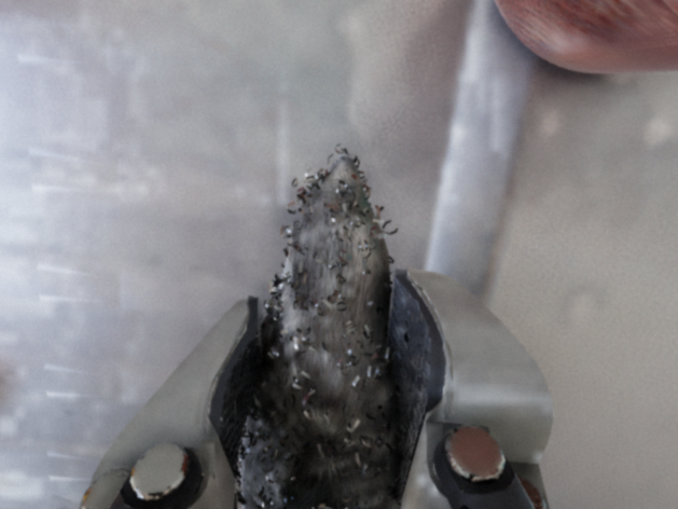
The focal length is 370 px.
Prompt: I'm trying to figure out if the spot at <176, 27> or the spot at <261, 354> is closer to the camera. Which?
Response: spot at <261, 354>

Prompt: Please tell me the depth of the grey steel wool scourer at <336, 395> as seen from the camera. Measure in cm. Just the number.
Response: 7.9

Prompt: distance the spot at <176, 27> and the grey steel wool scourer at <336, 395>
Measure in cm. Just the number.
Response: 12.3

